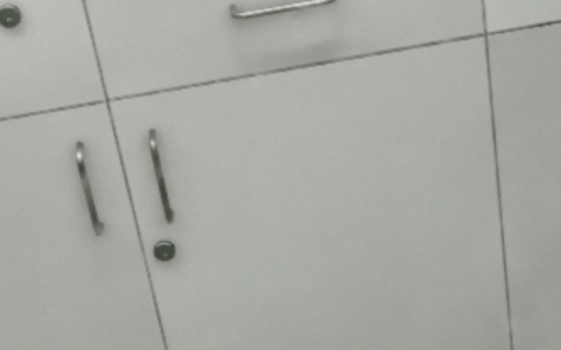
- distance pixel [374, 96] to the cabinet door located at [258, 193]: 17 cm
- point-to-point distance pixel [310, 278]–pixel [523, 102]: 31 cm
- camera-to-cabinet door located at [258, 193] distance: 145 cm
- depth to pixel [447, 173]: 145 cm
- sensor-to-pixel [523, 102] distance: 142 cm
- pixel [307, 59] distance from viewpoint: 138 cm
